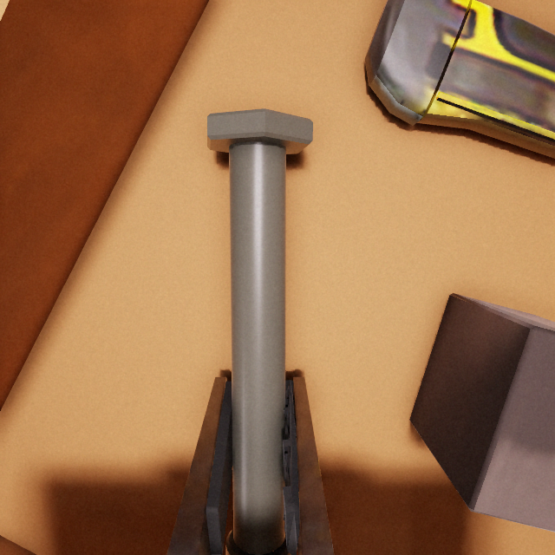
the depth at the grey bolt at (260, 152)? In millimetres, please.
Approximately 120 mm.
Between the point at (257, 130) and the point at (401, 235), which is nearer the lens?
The point at (257, 130).
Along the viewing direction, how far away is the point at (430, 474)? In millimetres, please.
Approximately 167 mm.
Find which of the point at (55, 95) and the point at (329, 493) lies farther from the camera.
The point at (329, 493).
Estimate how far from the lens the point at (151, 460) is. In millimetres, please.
Approximately 166 mm.
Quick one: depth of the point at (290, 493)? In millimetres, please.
Approximately 108 mm.
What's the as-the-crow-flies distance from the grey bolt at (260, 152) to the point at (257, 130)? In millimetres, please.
Approximately 9 mm.
